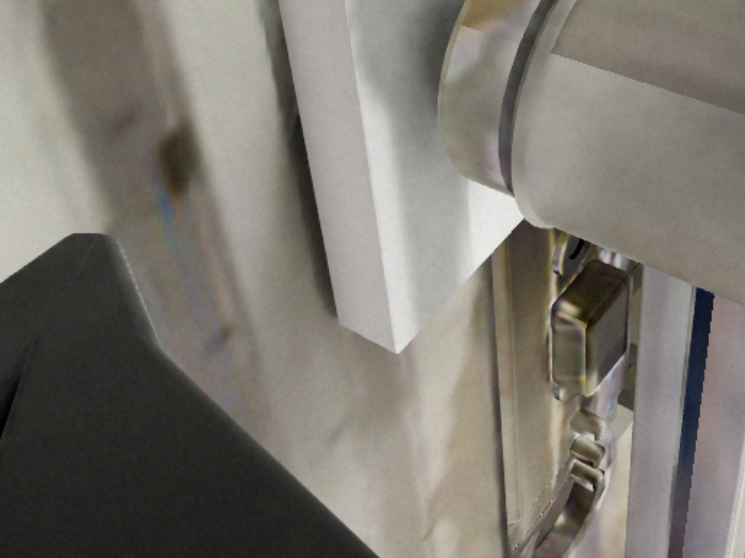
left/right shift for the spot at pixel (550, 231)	11.0 centimetres to the right
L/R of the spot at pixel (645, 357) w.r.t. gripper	right
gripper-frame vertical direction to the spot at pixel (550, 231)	down
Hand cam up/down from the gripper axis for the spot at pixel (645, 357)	down
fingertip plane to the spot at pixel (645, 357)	23.6 centimetres
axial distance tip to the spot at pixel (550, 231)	21.8 centimetres
